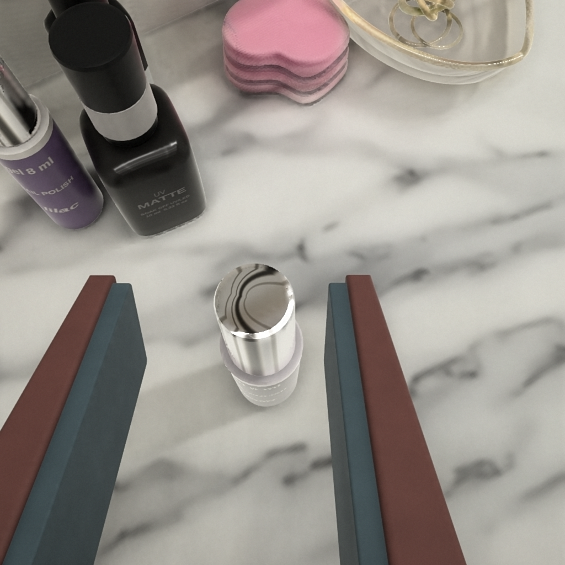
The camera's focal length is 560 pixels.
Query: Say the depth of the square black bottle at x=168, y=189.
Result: 17.5 cm.
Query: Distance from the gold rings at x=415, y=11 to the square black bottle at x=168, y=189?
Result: 12.4 cm.
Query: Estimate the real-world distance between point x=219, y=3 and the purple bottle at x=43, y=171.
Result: 11.8 cm.
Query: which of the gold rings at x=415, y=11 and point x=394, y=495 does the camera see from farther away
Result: The gold rings at x=415, y=11.
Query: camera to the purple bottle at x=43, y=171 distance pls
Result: 16.3 cm.
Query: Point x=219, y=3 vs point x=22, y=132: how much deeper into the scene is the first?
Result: 8.5 cm.
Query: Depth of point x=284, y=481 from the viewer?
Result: 17.4 cm.
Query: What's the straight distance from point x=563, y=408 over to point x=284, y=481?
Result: 9.3 cm.
